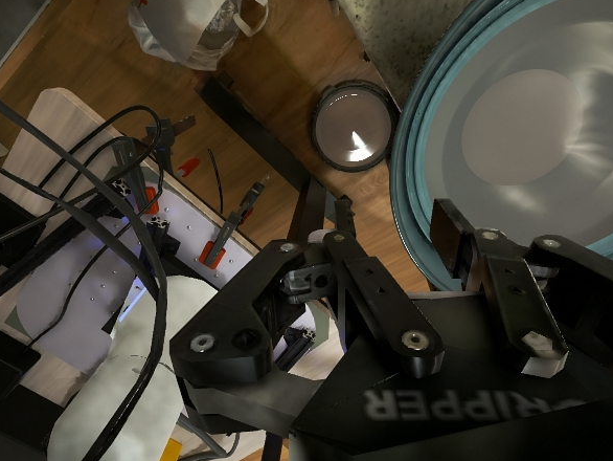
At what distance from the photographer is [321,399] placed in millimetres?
70

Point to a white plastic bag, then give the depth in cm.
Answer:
[184, 11], 81.5 cm

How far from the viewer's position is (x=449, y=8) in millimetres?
315

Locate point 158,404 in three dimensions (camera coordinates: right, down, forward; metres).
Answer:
(-0.159, 0.188, 0.370)

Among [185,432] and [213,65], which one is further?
[213,65]

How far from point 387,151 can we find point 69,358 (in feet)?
3.495

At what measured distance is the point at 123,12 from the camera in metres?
1.118

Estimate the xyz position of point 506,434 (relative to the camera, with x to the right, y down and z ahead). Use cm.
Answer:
(2.4, 2.5, 4.1)

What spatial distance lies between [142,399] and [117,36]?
3.993ft

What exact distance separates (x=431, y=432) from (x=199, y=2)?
0.981 m

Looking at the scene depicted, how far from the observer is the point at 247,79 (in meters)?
1.168

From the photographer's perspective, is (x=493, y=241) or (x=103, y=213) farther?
(x=103, y=213)

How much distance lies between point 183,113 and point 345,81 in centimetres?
58.2

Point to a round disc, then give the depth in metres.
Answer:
[337, 128], 1.208 metres

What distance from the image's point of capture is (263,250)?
118 mm

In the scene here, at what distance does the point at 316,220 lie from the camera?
38.33 inches

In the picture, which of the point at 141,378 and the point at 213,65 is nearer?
the point at 141,378

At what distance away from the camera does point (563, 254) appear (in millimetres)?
108

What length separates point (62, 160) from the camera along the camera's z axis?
483 mm
